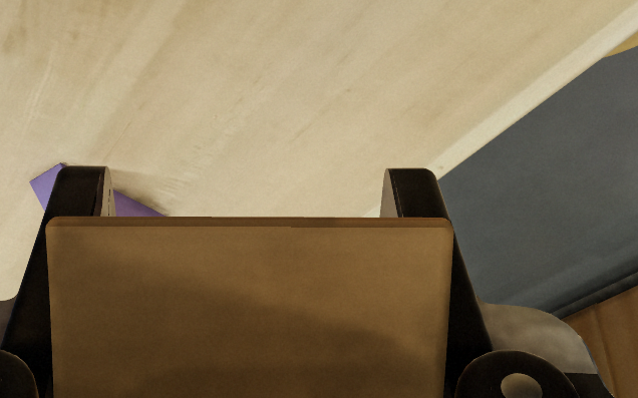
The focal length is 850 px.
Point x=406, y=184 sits 11.8 centimetres from the camera.
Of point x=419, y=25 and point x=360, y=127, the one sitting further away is point x=360, y=127.
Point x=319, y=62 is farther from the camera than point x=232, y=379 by 41.4 centimetres.
